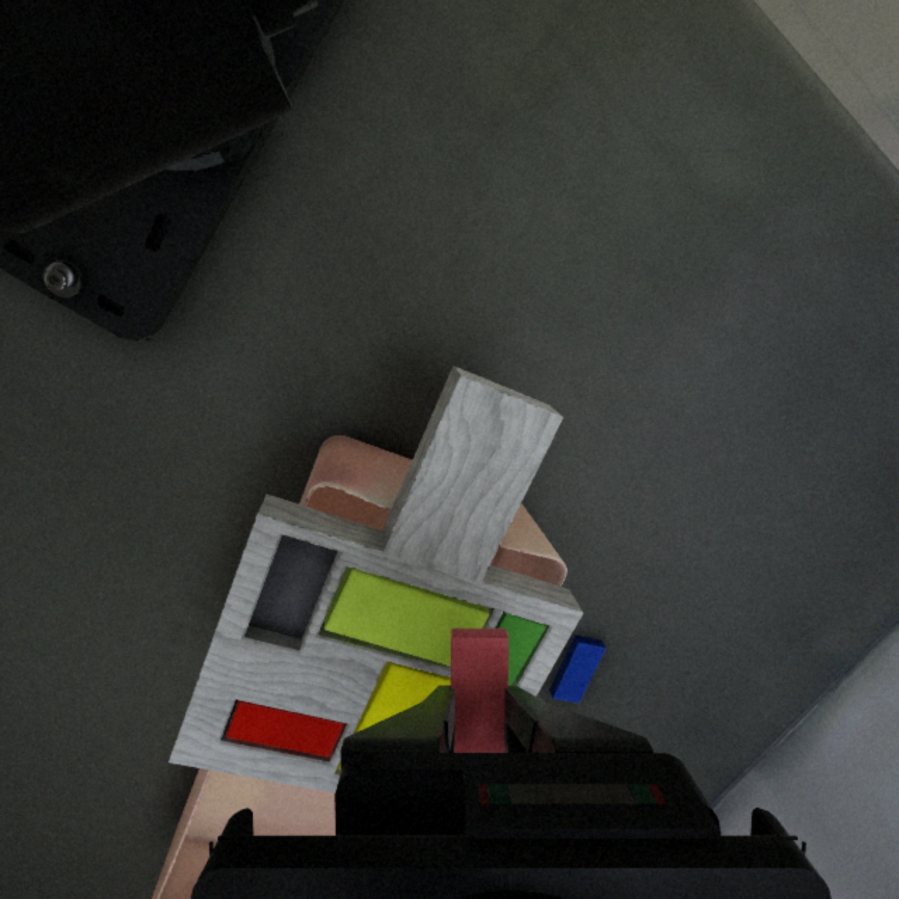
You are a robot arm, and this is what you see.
**Can you estimate how wide the small blue block at (x=579, y=679) actually is?
(A) 2.1 centimetres (B) 3.7 centimetres**
A

**In the actual world, the small red block at (x=256, y=725) is how far from the slotted board at (x=273, y=646)?
(A) 2.0 centimetres (B) 7.8 centimetres (C) 15.6 centimetres (D) 3.9 centimetres**
D

**I'd like the real length of the small blue block at (x=579, y=679), please.
(A) 4.4 centimetres (B) 9.3 centimetres (C) 2.1 centimetres**
A

**Can u tell how long the small red block at (x=256, y=725) is
(A) 4.3 centimetres (B) 2.1 centimetres**
A

**Can you tell how far the slotted board is from the camera?
(A) 20.7 centimetres (B) 34.0 centimetres**
A

